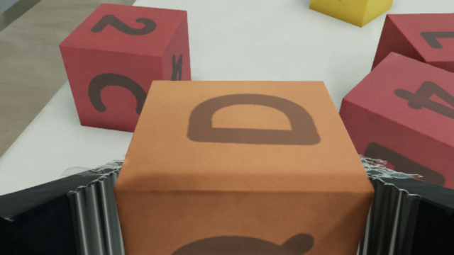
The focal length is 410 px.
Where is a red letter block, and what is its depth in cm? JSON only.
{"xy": [139, 49], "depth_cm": 18.9}
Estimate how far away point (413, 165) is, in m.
0.16
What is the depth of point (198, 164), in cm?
8.5
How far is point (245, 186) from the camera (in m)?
0.08
